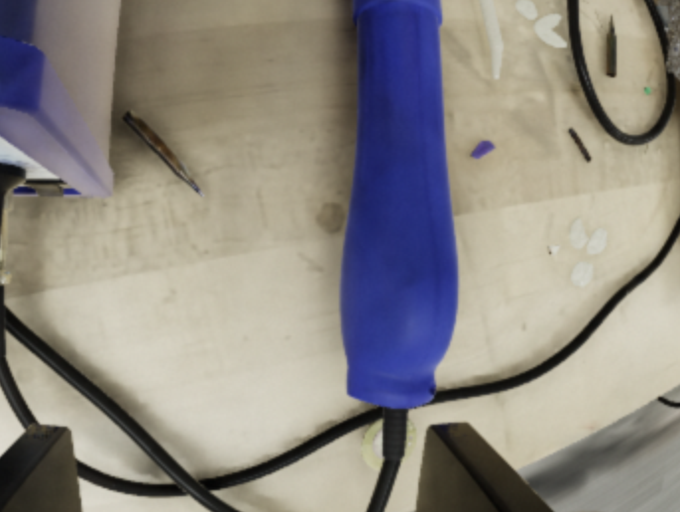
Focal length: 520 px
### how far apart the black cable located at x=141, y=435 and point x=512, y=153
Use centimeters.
About 21 centimeters apart.

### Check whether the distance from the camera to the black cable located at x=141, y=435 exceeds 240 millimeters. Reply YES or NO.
NO

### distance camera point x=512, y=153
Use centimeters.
Point x=512, y=153 sits about 24 centimeters away.

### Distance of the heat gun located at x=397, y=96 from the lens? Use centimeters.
That's 18 centimeters.

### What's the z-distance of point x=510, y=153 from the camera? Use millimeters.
The camera is 241 millimeters from point x=510, y=153.

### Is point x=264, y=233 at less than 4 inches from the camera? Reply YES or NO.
NO

